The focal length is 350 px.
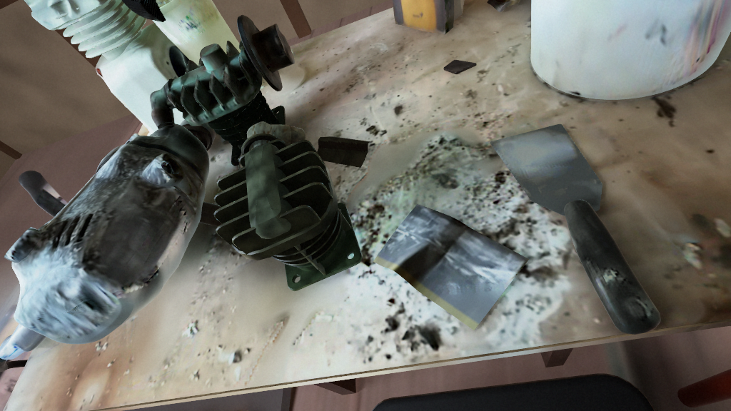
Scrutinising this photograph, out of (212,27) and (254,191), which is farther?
(212,27)

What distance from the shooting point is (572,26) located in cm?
32.2

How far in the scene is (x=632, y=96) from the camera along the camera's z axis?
34.8 centimetres

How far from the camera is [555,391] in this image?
71.0 centimetres

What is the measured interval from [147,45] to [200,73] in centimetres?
18.0

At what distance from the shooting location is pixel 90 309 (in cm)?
26.1

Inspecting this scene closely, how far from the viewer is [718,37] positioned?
1.013 ft

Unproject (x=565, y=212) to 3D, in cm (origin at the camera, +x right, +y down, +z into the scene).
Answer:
(17.1, 0.6, 29.8)

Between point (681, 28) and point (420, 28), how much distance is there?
1.103ft

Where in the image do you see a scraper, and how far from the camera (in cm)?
[533, 165], 34.3 cm

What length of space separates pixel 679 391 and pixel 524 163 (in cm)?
92.4

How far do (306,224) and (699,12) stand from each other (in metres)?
0.356

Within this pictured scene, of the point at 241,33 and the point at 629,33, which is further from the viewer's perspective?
the point at 241,33

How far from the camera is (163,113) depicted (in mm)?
418

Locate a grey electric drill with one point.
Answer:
(119, 207)

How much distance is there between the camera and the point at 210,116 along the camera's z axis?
1.310 feet

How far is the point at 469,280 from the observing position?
0.988 ft

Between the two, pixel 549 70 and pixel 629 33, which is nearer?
pixel 629 33

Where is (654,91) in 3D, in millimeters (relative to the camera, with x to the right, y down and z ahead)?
(283, -111, 341)
